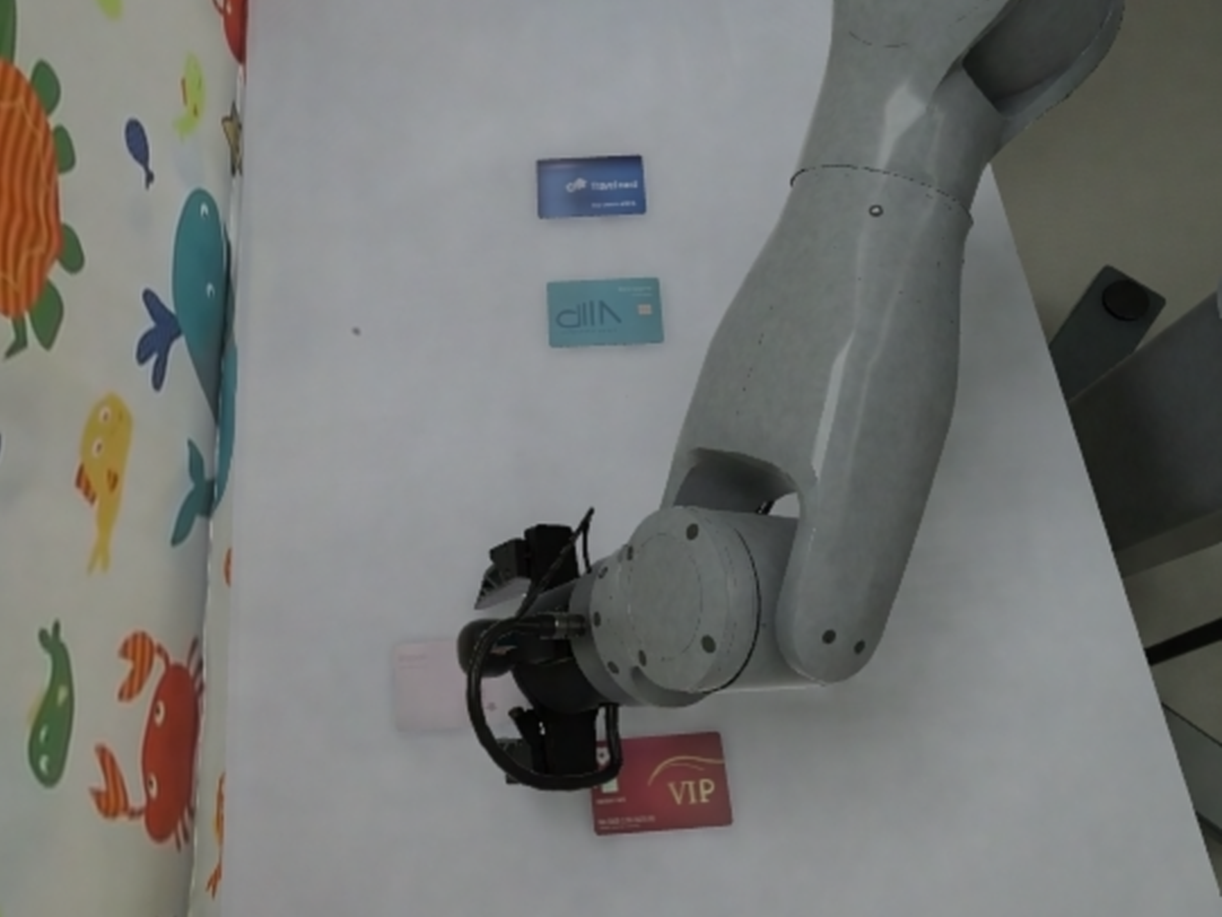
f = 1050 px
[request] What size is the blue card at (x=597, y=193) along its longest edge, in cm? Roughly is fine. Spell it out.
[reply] eight centimetres
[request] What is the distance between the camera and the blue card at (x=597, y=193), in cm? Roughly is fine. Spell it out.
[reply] eighty-three centimetres
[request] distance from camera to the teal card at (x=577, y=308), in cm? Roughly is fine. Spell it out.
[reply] seventy-nine centimetres
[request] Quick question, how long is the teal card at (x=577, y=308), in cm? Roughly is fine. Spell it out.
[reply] eight centimetres
